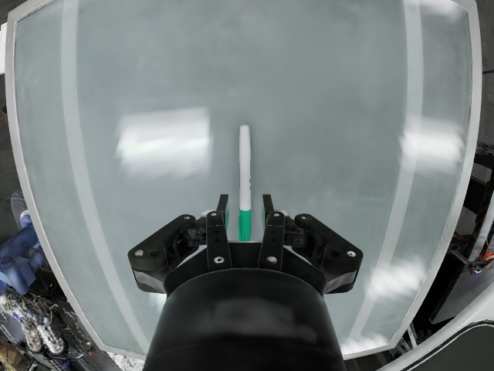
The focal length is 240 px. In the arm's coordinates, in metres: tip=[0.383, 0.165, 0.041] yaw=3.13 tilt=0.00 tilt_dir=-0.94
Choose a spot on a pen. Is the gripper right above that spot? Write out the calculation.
Pen: at (242, 192)
Where the gripper would land: (245, 194)
Error right in the image ≈ -0.003 m
Error up in the image ≈ 0.001 m
Image right, in the arm's axes = (cos(yaw), sin(yaw)) = (cos(3.13), sin(3.13)) = (-1.000, 0.012)
Image up, in the arm's axes = (-sin(yaw), cos(yaw)) = (-0.012, -1.000)
Move = error right × image right + error up × image up = -0.003 × (-1.000, 0.012) + 0.001 × (-0.012, -1.000) = (0.003, -0.001) m
New position = tip + move = (0.383, 0.165) + (0.003, -0.001) = (0.386, 0.164) m
Distance to move = √(0.003² + (-0.001)²) = 0.003 m
Lined up (within 0.02 m)? 0.003 < 0.02, so yes
